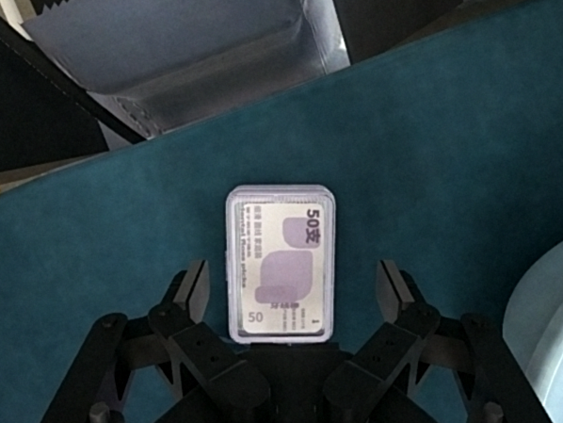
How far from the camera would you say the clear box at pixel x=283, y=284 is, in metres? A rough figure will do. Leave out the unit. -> 0.21
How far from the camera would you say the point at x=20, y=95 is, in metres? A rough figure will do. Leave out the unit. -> 0.38
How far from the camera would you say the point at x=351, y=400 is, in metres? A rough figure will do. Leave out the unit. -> 0.10
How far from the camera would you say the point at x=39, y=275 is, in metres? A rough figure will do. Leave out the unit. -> 0.23
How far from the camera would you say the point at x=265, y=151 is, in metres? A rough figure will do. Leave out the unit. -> 0.21
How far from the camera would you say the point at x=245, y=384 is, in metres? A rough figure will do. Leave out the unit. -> 0.11
